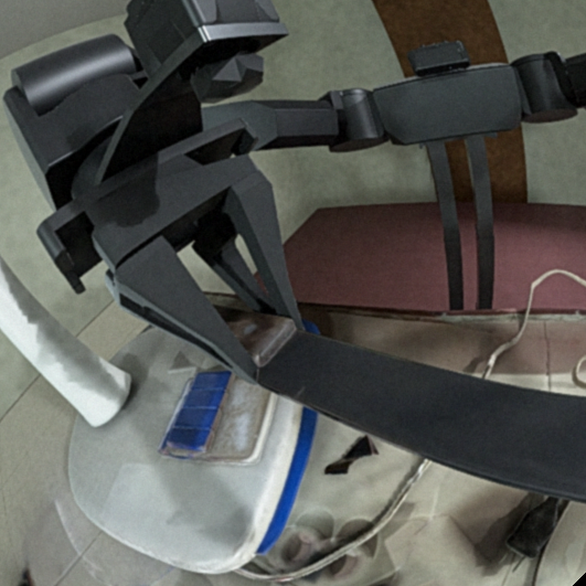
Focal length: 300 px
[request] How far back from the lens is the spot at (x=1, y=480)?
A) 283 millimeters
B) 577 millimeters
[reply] A
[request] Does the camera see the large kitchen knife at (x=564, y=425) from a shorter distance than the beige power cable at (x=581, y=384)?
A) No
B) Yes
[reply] B
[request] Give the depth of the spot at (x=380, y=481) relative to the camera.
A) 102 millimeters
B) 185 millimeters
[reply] B
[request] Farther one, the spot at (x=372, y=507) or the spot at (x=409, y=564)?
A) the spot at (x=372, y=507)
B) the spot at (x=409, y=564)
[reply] A
